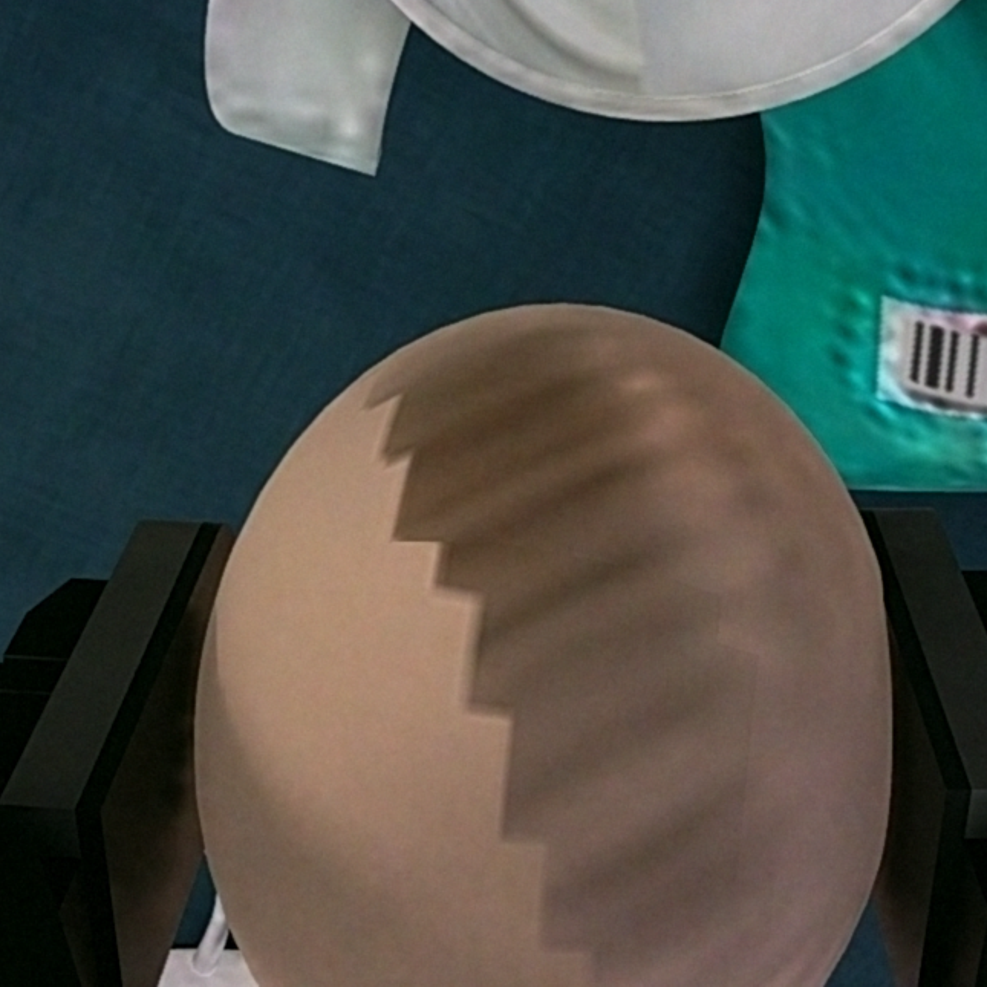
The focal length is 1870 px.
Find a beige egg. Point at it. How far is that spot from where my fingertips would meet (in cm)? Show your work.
Where the fingertips would meet: at (531, 627), depth ≈ 15.2 cm
Beige egg: at (484, 781), depth ≈ 11.5 cm
Ahead = object depth − fingertip depth = 11.5 − 15.2 = -3.7 cm
Right of the fingertips ≈ -0.4 cm
Down from the fingertips ≈ 0.5 cm
Straight-line distance = √(ahead² + right² + down²) = √((-3.7)² + (-0.4)² + 0.5²) = 3.8 cm
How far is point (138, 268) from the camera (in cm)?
31.5
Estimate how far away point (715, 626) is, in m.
0.119
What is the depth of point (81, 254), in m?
0.314
